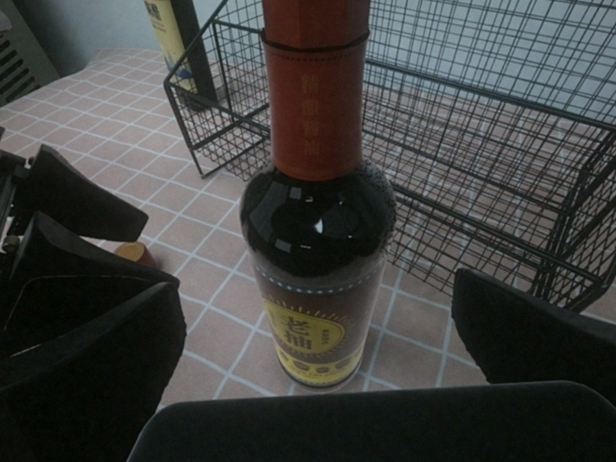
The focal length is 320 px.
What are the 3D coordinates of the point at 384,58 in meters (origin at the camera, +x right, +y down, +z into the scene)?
(0.120, -0.267, 0.486)

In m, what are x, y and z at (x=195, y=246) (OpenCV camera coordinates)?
(-0.110, 0.015, 0.309)

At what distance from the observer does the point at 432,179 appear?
0.362 meters

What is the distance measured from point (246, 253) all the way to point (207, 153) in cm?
17.7

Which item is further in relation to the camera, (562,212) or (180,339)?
(562,212)

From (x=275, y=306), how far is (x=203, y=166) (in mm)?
303

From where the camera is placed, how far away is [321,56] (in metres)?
0.069

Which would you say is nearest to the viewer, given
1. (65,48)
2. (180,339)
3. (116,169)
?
(180,339)

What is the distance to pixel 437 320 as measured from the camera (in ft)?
0.823

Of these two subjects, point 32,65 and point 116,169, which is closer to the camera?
point 116,169

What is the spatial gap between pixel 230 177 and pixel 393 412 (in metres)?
0.374

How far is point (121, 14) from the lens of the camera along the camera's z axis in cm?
62.2

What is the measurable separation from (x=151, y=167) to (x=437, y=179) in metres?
0.345

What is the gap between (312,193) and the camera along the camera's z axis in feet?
0.314

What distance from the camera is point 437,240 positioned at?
30.3cm

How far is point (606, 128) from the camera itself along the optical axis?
0.527 ft

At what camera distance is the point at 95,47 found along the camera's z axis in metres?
0.711
